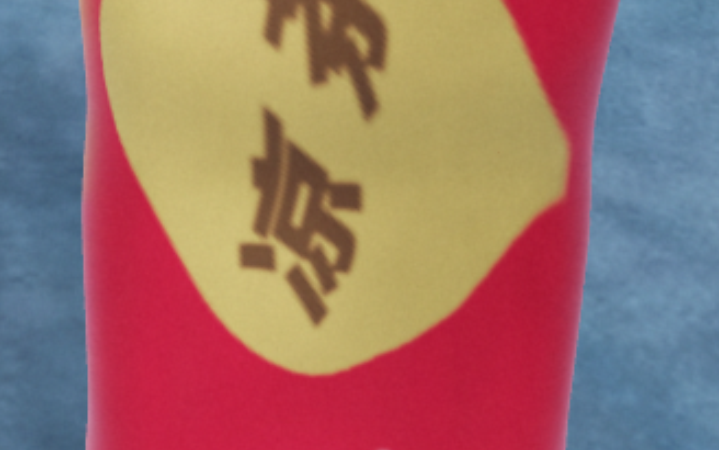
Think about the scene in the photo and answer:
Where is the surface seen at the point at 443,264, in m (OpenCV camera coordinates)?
(0.008, 0.004, 0.174)

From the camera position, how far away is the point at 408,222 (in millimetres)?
170

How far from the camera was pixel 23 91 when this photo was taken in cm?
30.7

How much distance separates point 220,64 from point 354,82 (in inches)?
0.47

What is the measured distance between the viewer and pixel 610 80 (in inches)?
12.48

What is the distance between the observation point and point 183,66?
0.506 feet

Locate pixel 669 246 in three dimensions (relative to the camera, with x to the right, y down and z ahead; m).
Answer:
(0.051, 0.004, 0.287)

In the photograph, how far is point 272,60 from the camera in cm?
15.2

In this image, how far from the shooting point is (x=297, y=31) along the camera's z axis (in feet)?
0.49

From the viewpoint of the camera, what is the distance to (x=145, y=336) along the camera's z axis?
18.2 cm

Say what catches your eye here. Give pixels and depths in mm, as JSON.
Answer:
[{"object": "red bottle", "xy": [389, 119], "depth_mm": 159}]

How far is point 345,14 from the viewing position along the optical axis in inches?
5.84
